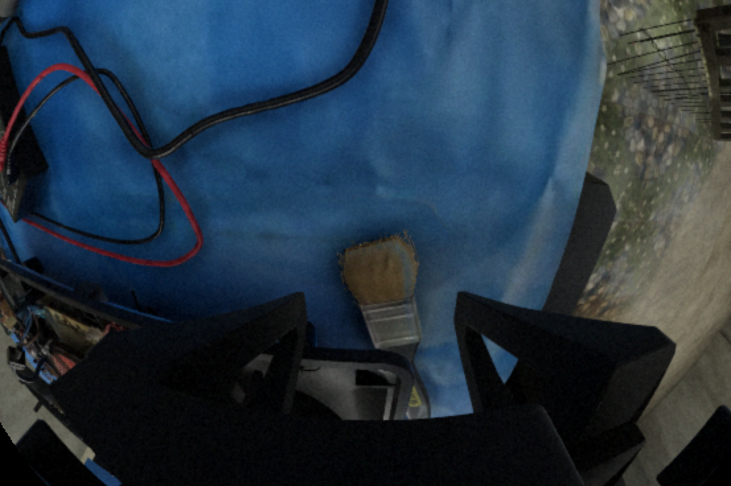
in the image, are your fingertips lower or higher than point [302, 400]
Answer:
The fingertips are higher in the image.
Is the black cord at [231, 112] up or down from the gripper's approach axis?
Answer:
Go up.
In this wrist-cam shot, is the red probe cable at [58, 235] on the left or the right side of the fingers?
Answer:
My answer: left.
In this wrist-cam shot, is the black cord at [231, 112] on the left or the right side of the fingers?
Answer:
My answer: left.
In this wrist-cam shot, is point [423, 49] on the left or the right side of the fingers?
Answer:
My answer: right.
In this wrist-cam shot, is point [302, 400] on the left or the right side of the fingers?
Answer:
My answer: left.
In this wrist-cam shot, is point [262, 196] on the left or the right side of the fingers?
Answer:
My answer: left.
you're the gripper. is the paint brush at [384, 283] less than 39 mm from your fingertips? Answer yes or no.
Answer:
Yes.
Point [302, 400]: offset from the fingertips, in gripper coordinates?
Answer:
Move 47 mm left, 93 mm down and 27 mm forward.
